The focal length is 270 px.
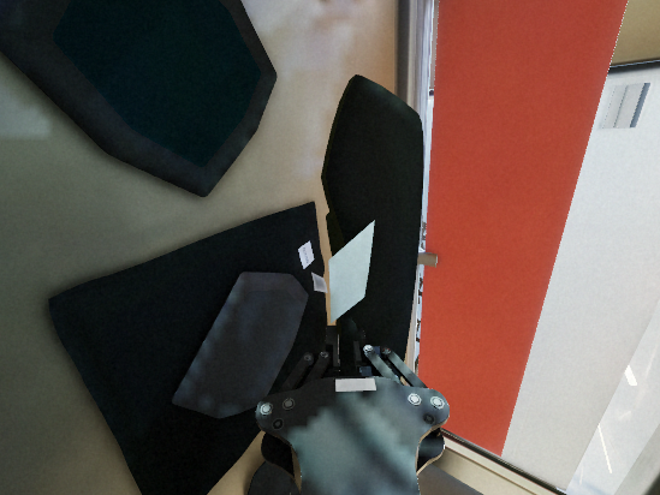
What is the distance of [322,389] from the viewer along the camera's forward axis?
13.7 centimetres

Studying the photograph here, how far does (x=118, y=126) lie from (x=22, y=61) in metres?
0.053

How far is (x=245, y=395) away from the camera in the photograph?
1.160 feet

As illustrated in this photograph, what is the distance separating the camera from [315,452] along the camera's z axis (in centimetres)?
11.1

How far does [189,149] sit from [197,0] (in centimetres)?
12.8

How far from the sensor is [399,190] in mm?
162

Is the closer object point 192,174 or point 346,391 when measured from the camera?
point 346,391

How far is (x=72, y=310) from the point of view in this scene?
200 millimetres

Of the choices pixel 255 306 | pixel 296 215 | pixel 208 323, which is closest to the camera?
pixel 208 323

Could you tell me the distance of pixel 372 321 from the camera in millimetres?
187

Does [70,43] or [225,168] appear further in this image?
[225,168]

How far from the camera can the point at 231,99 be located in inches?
10.47

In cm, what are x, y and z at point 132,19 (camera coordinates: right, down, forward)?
(-14.5, -16.9, 18.8)

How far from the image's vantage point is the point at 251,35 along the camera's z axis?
10.72 inches

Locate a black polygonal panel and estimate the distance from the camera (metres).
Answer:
(200, 54), 0.233 metres

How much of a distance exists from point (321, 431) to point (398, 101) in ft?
0.563

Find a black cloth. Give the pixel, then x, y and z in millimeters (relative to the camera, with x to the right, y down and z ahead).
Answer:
(142, 362), at (-170, 103, 249)

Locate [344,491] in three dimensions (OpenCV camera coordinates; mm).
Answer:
(5, 86, 99)

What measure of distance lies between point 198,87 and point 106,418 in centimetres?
30.0
